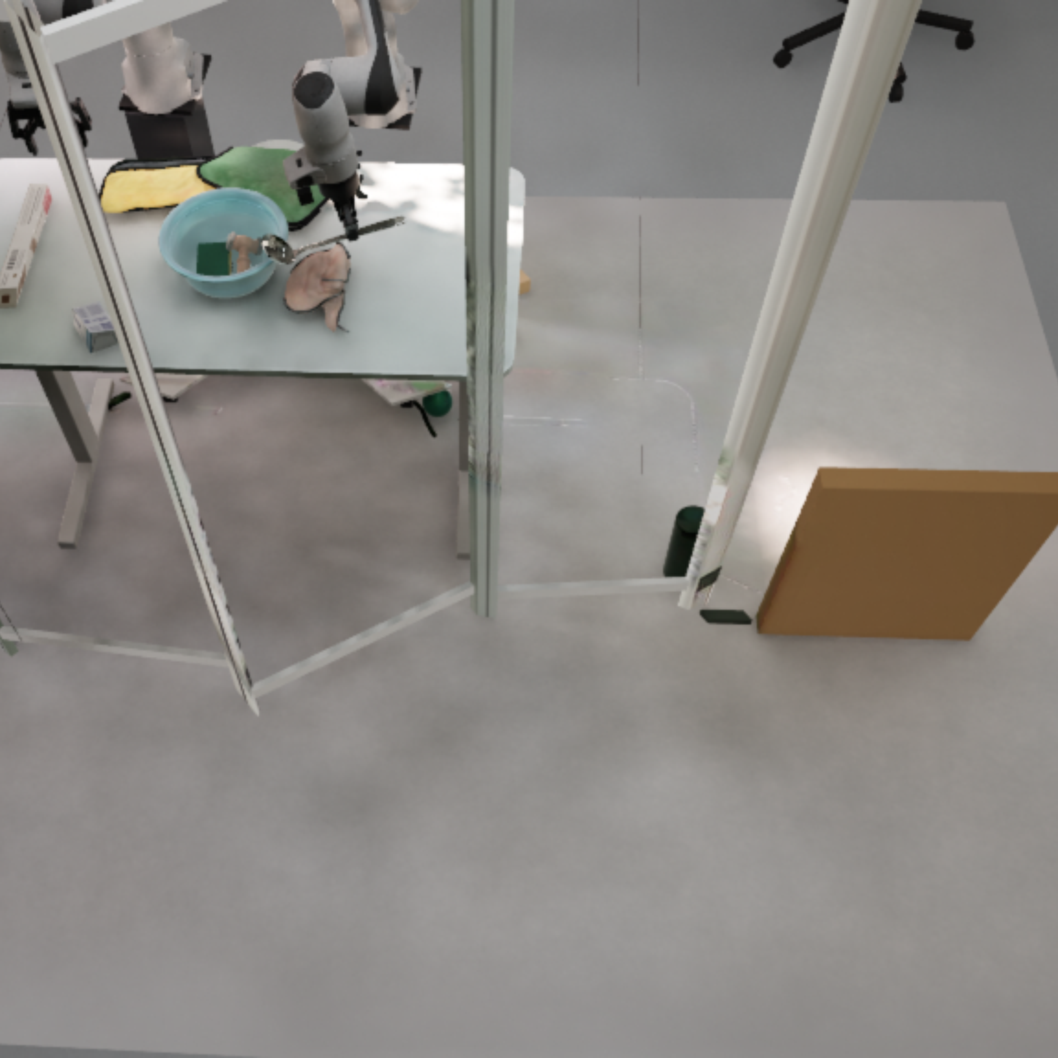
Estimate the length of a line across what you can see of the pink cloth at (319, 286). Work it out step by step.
True span ~ 11.8 cm
Edge pixels: (286, 285), (343, 287)
Apparent span = sqrt((343 - 286)**2 + (287 - 285)**2) = 57 px
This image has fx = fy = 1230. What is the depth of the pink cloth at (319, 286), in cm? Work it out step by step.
Distance from the camera = focal length * true span / apparent span = 1230 * 11.8 / 57 = 254.6 cm
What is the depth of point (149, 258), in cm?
254.3
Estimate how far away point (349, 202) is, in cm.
221.8
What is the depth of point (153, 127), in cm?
281.7
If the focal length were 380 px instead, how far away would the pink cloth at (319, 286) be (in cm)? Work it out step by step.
Distance from the camera = focal length * true span / apparent span = 380 * 11.8 / 57 = 78.7 cm
